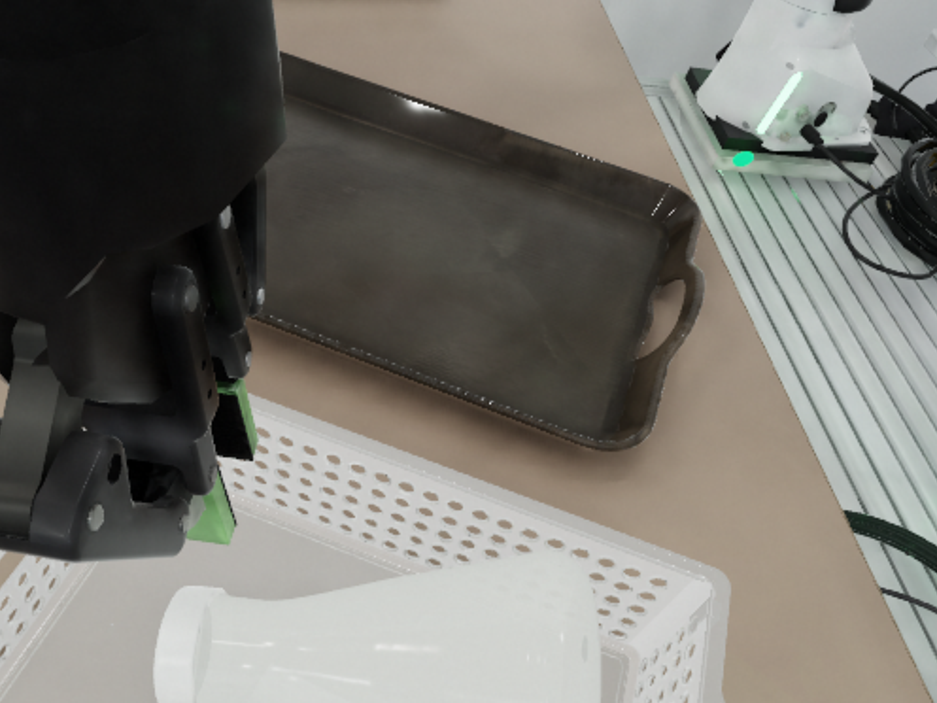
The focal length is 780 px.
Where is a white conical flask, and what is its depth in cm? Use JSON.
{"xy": [427, 679], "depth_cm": 27.7}
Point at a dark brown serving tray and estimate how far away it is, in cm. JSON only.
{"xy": [456, 240], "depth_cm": 55.7}
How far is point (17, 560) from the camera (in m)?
0.373
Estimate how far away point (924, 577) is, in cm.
63.2
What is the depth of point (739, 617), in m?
0.410
